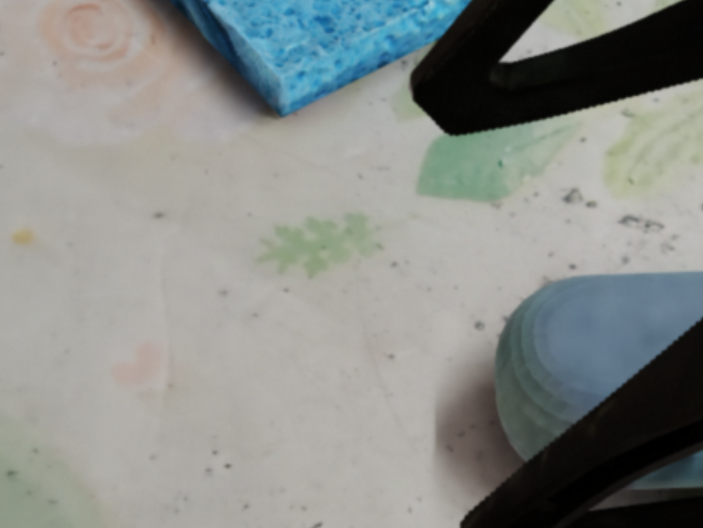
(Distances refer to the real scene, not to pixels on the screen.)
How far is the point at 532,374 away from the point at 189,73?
17.7 cm

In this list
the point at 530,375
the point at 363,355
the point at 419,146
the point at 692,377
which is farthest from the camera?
the point at 419,146

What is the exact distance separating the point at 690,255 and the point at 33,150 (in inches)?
7.58

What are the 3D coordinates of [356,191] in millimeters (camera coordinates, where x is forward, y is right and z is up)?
(834, 1, 21)

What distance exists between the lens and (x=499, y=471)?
0.766 metres

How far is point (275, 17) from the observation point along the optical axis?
2.818 feet

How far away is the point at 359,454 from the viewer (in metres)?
0.769

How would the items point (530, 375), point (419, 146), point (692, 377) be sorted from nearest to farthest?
point (692, 377), point (530, 375), point (419, 146)

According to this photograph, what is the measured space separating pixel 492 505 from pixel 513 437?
12.52 inches

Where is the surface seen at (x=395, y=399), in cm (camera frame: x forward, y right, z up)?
(78.2, 1.2, -3.7)

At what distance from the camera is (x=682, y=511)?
43.7 centimetres

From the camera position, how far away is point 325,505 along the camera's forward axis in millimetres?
758

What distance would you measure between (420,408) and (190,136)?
0.122 metres

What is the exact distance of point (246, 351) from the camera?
0.793 m

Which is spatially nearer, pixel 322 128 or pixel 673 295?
pixel 673 295

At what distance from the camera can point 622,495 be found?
76.0cm

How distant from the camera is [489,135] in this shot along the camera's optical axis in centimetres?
84.9

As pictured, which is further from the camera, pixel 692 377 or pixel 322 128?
pixel 322 128

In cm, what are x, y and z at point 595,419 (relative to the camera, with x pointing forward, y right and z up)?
(41.9, 3.5, -2.3)

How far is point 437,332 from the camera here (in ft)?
2.618

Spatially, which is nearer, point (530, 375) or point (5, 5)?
point (530, 375)

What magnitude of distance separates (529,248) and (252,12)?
0.114 m

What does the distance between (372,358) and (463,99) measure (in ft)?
0.967
